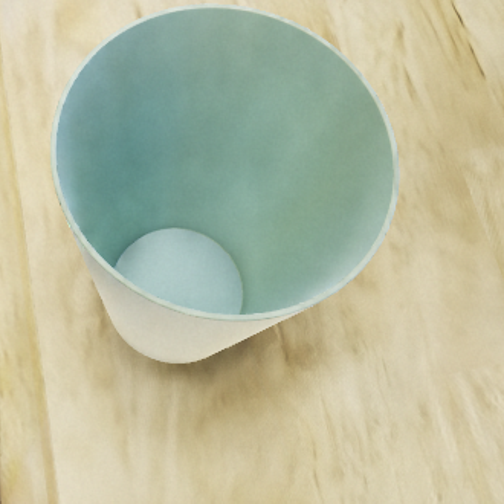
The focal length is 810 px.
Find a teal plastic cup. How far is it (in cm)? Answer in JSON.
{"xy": [188, 190], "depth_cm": 30.3}
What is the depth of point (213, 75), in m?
0.247
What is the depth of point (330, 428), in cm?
30.5
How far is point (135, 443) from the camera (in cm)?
29.5
